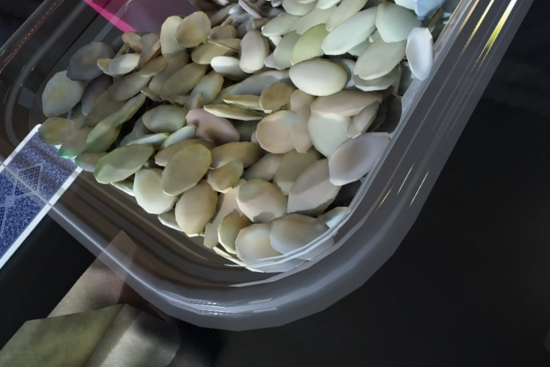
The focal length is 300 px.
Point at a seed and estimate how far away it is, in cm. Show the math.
Position in the image: (326, 84)
Endpoints: (290, 77), (348, 77)
Size in pixels = 348 - 290 = 58 px
True size ≈ 1.6 cm
Depth = focal length · true size / size in pixels = 300 · 1.6 / 58 = 8.3 cm
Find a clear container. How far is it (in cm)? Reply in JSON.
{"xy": [19, 73], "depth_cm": 11.0}
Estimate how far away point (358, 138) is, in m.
0.070
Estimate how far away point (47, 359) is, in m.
0.097
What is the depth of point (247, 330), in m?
0.109
